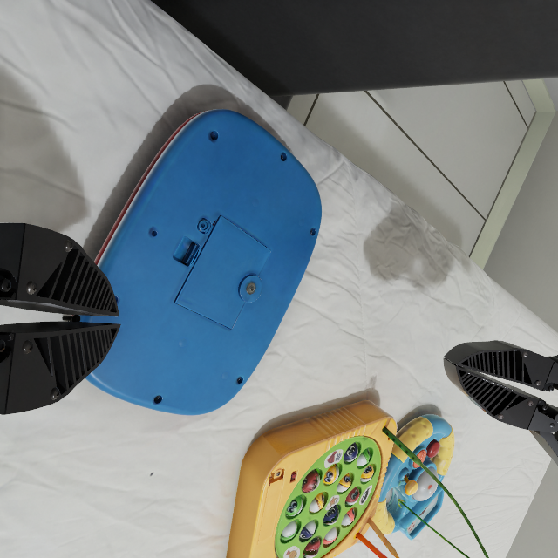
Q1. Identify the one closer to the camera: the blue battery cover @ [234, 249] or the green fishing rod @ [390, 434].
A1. The blue battery cover

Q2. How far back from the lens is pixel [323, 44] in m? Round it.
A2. 0.35 m

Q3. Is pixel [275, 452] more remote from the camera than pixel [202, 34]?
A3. No

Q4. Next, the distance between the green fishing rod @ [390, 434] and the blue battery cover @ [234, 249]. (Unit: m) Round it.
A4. 0.26 m

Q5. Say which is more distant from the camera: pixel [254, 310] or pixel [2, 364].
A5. Pixel [254, 310]

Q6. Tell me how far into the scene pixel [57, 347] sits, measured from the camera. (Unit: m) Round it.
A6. 0.14 m

